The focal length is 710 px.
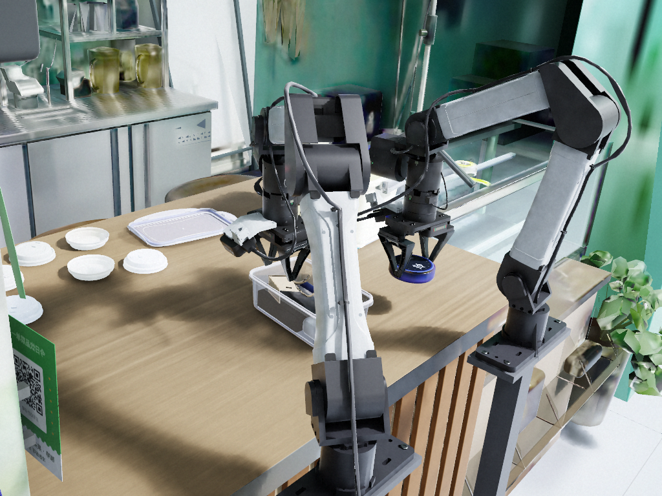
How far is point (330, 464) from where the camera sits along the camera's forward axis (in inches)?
31.39

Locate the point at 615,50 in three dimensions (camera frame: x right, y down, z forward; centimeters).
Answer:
(102.1, -70.8, 256.1)

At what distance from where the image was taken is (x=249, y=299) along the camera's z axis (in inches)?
49.81

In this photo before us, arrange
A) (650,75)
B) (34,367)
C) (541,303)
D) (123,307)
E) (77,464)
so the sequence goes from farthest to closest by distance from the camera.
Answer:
(650,75), (123,307), (541,303), (77,464), (34,367)

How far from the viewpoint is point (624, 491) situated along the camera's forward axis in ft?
7.935

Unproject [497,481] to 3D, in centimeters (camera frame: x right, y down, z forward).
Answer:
(29.1, 40.9, 124.9)

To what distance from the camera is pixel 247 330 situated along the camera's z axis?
1.167 m

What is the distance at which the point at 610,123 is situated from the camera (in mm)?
980

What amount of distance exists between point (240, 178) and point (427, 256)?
1.584m

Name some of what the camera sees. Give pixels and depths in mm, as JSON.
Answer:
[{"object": "blue rimmed container lid", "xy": [156, 228], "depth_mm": 1515}, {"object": "white cup lid", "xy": [146, 265], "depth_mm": 1323}]

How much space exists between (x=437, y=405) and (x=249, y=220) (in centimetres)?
57.7

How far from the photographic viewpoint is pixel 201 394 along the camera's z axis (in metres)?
1.001

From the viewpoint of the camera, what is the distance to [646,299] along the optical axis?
2.527 metres

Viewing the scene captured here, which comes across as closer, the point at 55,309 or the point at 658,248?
the point at 55,309

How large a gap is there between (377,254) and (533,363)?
457 mm

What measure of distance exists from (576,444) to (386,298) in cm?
167.3

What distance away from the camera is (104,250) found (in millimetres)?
1398

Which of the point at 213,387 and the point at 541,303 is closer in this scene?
the point at 213,387
